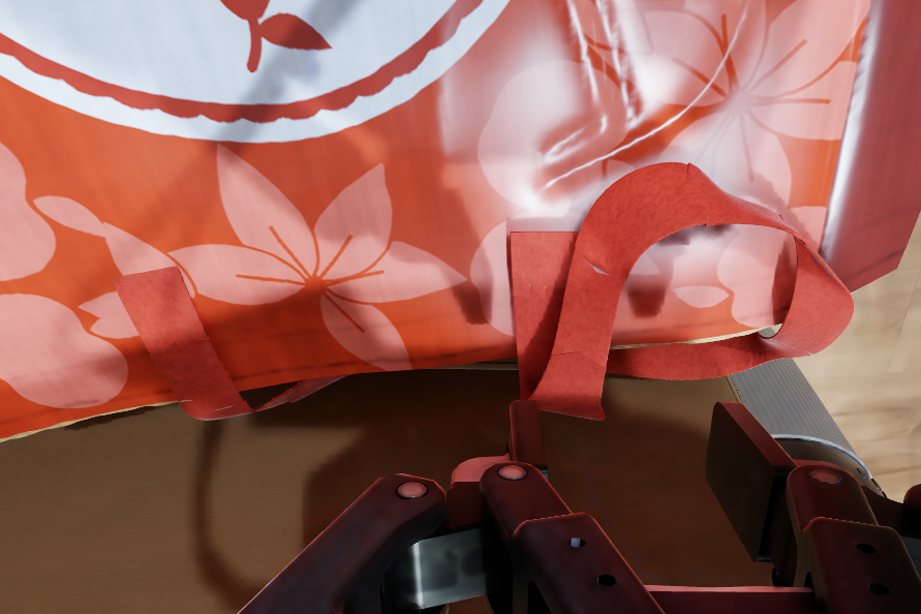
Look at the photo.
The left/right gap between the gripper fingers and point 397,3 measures 5.4 centimetres left.
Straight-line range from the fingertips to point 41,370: 17.3 centimetres.
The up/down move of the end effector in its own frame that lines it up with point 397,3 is 9.9 centimetres up.
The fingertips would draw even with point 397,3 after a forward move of 0.7 centimetres.
